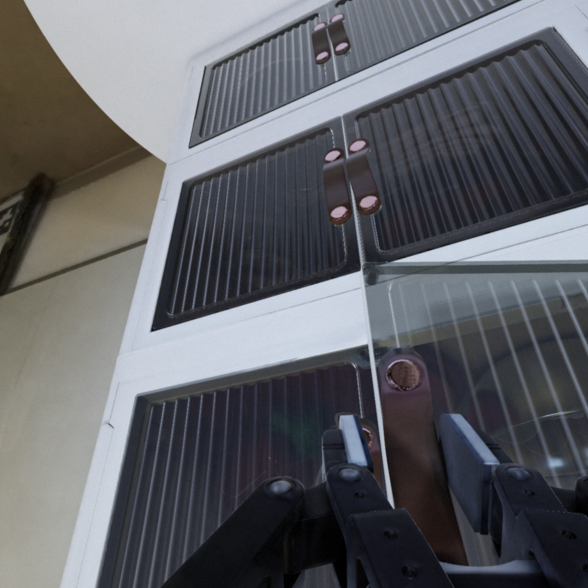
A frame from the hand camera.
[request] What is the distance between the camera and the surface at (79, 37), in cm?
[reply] ~68.3 centimetres
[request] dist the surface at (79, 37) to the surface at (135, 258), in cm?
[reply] ~64.7 centimetres
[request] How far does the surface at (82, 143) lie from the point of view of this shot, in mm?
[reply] ~1665 millimetres
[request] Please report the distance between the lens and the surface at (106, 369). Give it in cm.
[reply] ~104.5 centimetres
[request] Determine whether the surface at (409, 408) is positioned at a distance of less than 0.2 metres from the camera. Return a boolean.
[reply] true
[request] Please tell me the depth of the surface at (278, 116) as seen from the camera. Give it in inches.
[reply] ~19.7 inches
